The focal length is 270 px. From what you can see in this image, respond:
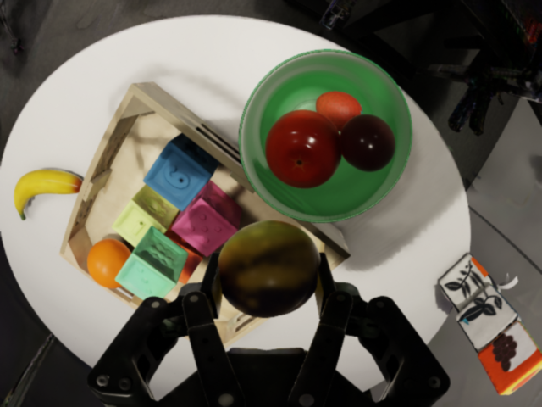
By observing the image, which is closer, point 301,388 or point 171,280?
point 301,388

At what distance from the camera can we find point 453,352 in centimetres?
79.9

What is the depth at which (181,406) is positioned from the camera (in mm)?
69

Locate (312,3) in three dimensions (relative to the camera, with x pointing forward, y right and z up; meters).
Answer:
(0.706, 0.139, 0.663)

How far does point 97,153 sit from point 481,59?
498 mm

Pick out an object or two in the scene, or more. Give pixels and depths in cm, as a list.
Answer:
- white black block [480,320]: 28.0 cm
- red fruit [302,150]: 22.1 cm
- soft toy cube [471,279]: 33.8 cm
- green cube [143,269]: 23.8 cm
- blue cube [185,173]: 25.1 cm
- orange white block [506,361]: 20.7 cm

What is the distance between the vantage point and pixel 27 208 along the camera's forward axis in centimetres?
32.8

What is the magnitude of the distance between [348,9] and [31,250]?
25.15 inches

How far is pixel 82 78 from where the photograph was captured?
9.82 inches

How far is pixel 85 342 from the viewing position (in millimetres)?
497

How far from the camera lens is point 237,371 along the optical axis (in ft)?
0.279

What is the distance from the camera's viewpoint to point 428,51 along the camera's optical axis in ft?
2.786

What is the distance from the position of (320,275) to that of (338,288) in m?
0.012

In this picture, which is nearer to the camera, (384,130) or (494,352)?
(384,130)

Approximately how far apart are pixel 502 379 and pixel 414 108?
0.374 m

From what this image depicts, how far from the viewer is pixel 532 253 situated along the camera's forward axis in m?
0.657

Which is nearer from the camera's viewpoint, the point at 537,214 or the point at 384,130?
the point at 384,130

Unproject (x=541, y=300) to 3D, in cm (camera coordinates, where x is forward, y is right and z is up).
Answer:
(54.4, 95.5, -34.2)
